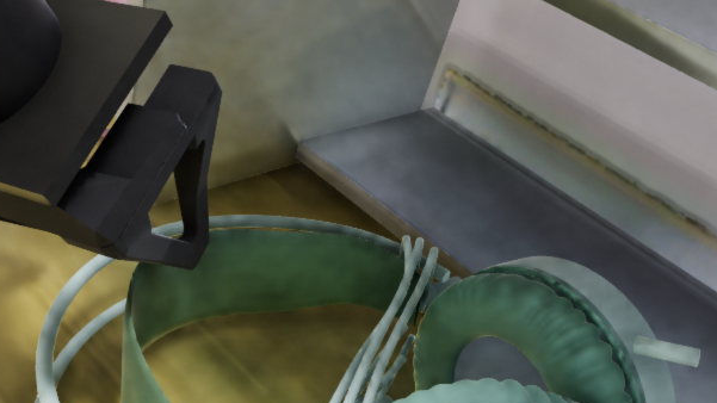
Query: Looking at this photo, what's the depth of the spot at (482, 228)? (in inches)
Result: 17.3in
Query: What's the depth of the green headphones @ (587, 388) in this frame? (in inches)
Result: 9.7in
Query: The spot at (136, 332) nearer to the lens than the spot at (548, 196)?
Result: yes
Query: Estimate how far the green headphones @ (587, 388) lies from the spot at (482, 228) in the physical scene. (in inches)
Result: 7.8in
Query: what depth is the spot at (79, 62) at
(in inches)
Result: 8.5in
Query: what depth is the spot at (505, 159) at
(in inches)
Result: 20.5in
